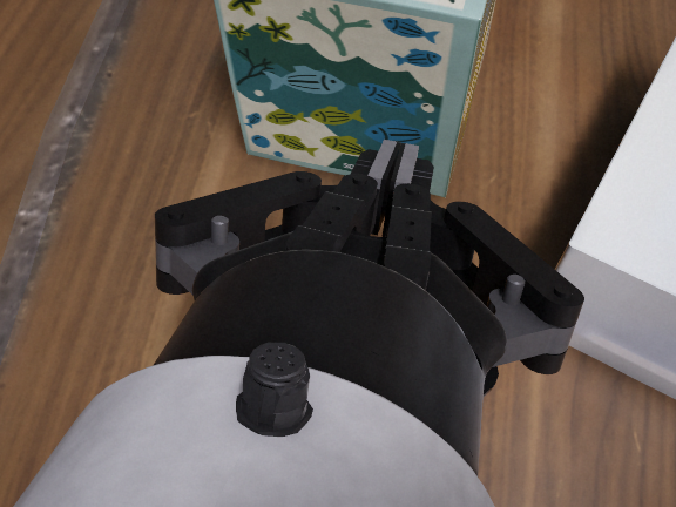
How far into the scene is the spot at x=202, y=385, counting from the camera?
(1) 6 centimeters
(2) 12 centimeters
(2)

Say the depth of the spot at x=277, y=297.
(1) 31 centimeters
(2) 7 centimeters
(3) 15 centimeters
(3)

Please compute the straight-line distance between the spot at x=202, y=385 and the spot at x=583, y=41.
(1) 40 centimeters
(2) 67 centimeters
(1)

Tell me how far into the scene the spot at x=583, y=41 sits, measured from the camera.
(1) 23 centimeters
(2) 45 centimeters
(2)

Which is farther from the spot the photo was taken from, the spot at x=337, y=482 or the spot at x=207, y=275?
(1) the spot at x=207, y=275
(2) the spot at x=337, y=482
(1)

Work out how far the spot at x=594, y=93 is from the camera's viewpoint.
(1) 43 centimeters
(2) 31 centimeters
(1)

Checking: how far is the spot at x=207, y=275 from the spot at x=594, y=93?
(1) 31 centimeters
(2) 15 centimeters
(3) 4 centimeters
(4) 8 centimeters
(1)

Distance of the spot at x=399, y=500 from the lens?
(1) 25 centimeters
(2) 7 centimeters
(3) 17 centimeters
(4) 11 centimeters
(4)

